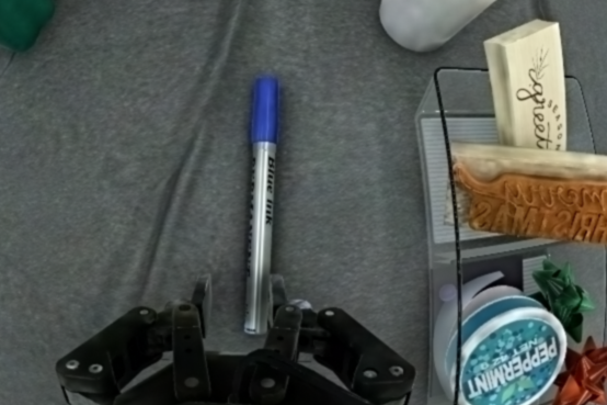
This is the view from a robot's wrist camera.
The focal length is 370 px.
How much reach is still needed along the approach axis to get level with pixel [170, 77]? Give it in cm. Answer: 6.8 cm along the approach axis.
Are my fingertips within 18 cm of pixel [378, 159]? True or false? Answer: true
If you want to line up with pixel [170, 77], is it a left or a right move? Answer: That's left.
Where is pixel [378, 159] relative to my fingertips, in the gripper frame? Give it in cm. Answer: In the end effector's own frame, reaching pixel [378, 159] takes a move of 9.1 cm to the right, 7.1 cm up and 4.3 cm forward.
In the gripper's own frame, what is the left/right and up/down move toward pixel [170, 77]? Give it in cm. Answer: Go 5.2 cm to the left and 12.6 cm up.
